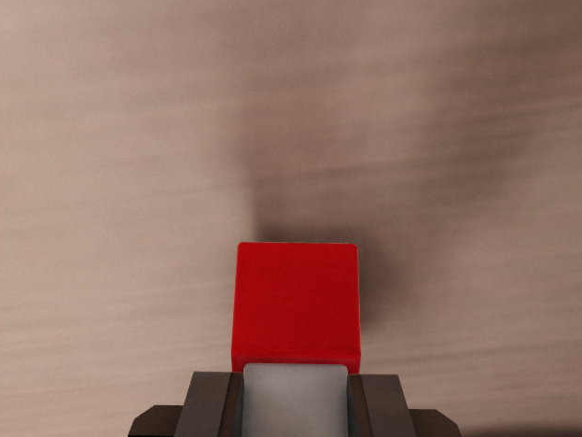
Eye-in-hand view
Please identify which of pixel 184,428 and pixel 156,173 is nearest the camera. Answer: pixel 184,428
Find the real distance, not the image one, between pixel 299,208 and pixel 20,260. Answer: 49 millimetres
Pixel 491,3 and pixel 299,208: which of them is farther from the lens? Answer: pixel 299,208
